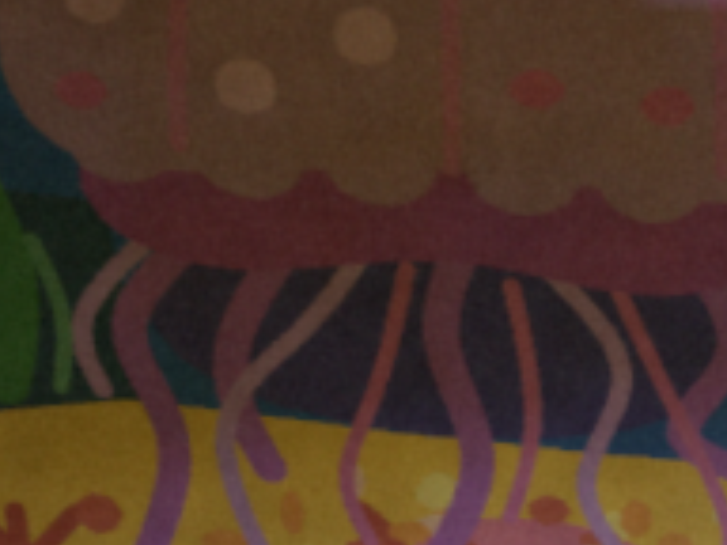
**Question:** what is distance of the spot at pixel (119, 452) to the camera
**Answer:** Roughly 4 inches.

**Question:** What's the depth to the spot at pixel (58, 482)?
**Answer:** Roughly 4 inches.

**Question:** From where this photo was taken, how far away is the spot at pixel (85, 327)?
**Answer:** Roughly 3 inches.

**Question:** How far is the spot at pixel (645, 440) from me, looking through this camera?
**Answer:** Roughly 3 inches.

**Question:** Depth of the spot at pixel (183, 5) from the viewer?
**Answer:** Roughly 3 inches.

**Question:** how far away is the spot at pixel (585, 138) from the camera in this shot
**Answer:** Roughly 3 inches.

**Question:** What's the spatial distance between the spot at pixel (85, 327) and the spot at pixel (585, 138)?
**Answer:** Roughly 1 inch.

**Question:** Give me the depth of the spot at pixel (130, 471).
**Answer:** Roughly 4 inches.

